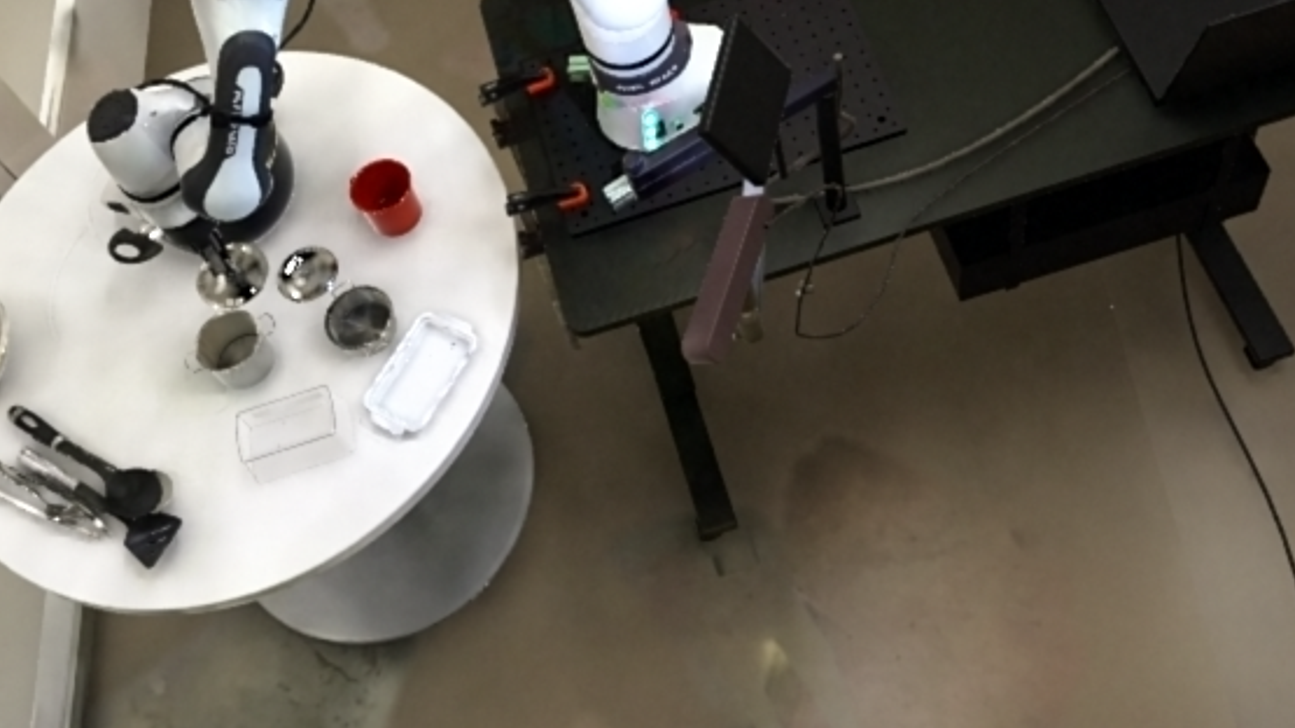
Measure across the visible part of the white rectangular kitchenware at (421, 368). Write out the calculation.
True size: about 18.1 cm
Edges: (383, 426), (456, 317)
Size in pixels = sqrt((456 - 383)^2 + (426 - 317)^2) = 131 px
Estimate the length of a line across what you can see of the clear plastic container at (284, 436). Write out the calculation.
True size: about 15.4 cm
Edges: (238, 452), (349, 415)
Size in pixels = sqrt((349 - 238)^2 + (452 - 415)^2) = 117 px
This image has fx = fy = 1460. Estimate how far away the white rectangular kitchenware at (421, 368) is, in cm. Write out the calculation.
Distance from the camera = focal length * true size / size in pixels = 1460 * 18.1 / 131 = 201.7 cm
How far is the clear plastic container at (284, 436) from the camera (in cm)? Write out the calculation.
Distance from the camera = focal length * true size / size in pixels = 1460 * 15.4 / 117 = 192.2 cm
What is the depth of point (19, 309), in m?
2.20
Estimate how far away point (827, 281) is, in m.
2.76
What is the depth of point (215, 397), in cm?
204.7
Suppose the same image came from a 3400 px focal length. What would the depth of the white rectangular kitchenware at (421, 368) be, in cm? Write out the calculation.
Distance from the camera = focal length * true size / size in pixels = 3400 * 18.1 / 131 = 469.8 cm
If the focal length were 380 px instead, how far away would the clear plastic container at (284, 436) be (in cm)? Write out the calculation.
Distance from the camera = focal length * true size / size in pixels = 380 * 15.4 / 117 = 50.0 cm
